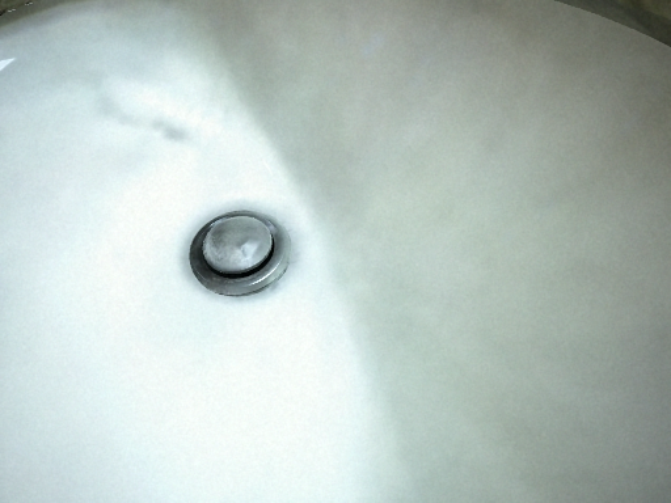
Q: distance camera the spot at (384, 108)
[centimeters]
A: It's about 11.3 cm away.
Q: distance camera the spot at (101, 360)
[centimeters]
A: It's about 8.7 cm away.
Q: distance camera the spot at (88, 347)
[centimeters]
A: It's about 8.8 cm away.
